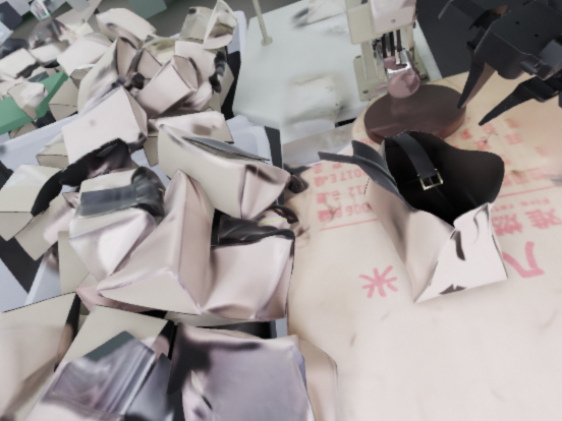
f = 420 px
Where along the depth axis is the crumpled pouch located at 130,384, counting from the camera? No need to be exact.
59 cm.
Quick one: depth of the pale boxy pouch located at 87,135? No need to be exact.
99 cm.
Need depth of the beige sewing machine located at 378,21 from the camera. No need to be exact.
77 cm.
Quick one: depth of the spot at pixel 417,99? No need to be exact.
99 cm.
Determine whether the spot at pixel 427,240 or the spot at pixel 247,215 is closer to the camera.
The spot at pixel 427,240.
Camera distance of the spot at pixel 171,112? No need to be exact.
118 cm.
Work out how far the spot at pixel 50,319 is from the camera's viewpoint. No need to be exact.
74 cm.
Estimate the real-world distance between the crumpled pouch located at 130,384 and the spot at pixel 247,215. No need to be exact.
37 cm.
